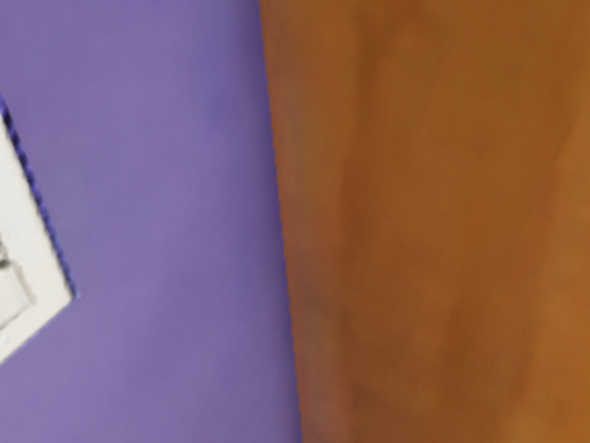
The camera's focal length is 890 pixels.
- Pick the farther one: the spot at pixel 451,145 or the spot at pixel 52,434. Answer in a sentence.
- The spot at pixel 52,434 is the more distant one.
- So how far away from us is the spot at pixel 136,96 in this picture in centimetres? Round it. Tell me briefly.
- Approximately 42 cm.
- From where the camera is, is the spot at pixel 524,194 the more distant one compared to the spot at pixel 334,323?
- nope
- How far back from the lens is the spot at pixel 330,191 in centimetres? Round it. Answer in a sentence.
- It's about 52 cm away.
- What's the depth of the spot at pixel 567,363 in this frame in centimetres? Round it. Tell me briefly.
- Roughly 47 cm.
- how far is the spot at pixel 52,434 from the spot at pixel 334,323 in real life
In centimetres, please. Round it. Tell me briefly.
- approx 21 cm
- In three-dimensional space, how far apart are the spot at pixel 330,191 and the spot at pixel 451,145 in centimetres? Round it. Tell me briefly.
- Roughly 11 cm in a straight line.
